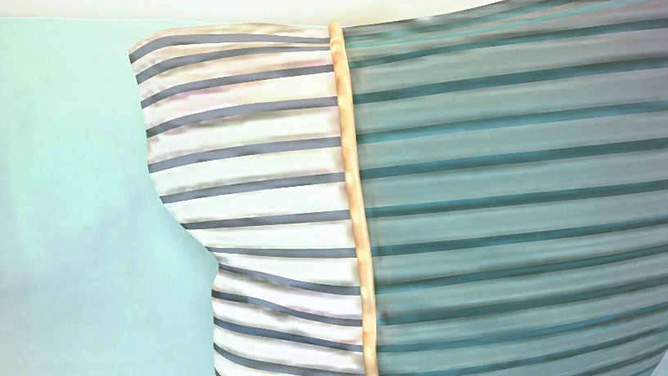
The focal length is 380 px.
Tell which is farther away: the surface at [545, 355] or the surface at [402, 128]. surface at [545, 355]
What's the range from the camera to the surface at [585, 272]? Answer in centimeters. 28.5
Work out how far the surface at [369, 213] is from the camera's viewpoint. Answer in centimeters. 26.9
Could you check if the surface at [417, 112] is closer to the camera than 10 cm? Answer yes or no. No.
dist the surface at [402, 128] to the surface at [585, 272]? Answer in centimeters. 16.8
Is the surface at [418, 285] more distant from the camera than 22 cm? Answer yes or no. Yes.
